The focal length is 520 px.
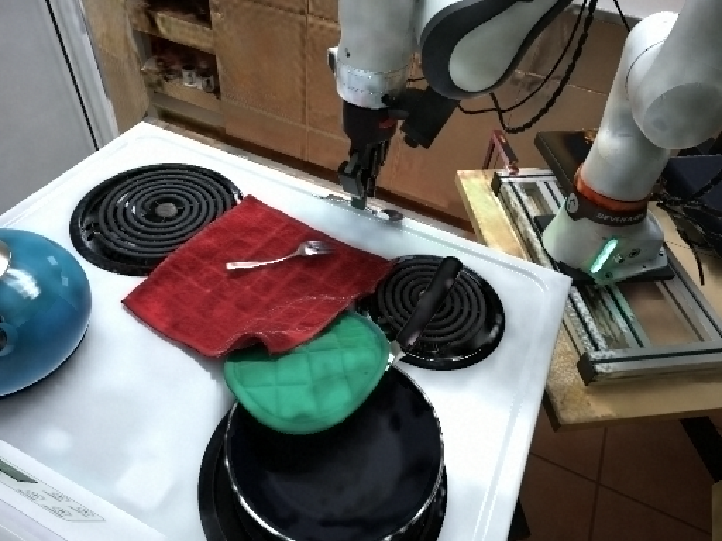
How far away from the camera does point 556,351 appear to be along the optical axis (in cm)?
86.2

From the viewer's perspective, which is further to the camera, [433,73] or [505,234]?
[505,234]

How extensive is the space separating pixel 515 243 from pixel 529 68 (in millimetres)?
809

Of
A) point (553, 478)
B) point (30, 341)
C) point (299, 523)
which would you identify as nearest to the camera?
point (299, 523)

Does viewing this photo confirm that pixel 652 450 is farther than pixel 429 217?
No

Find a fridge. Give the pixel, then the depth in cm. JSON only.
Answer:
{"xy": [85, 41], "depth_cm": 100.1}

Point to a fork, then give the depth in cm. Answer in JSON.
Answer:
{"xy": [303, 248], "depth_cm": 70.9}

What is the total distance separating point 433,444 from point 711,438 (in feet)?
4.531

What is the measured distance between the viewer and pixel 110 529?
1.029 feet

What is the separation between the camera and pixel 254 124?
2.203 meters

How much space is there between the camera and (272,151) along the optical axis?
233.6 centimetres

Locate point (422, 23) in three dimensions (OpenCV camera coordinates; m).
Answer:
(0.064, -0.258, 0.544)

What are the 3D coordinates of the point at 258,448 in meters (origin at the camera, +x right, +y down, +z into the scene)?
(-0.101, 0.177, 0.516)

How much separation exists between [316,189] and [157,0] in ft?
5.924

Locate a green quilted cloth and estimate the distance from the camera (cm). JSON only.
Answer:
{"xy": [262, 379], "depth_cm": 52.9}

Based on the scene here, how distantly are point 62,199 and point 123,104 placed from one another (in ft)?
5.159

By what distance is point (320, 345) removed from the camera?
56.7 cm

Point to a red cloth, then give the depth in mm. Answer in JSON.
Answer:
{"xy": [198, 288], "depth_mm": 665}

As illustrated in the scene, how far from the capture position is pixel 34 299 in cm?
51.7

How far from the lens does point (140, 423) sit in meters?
0.544

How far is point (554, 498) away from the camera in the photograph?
1.437 meters
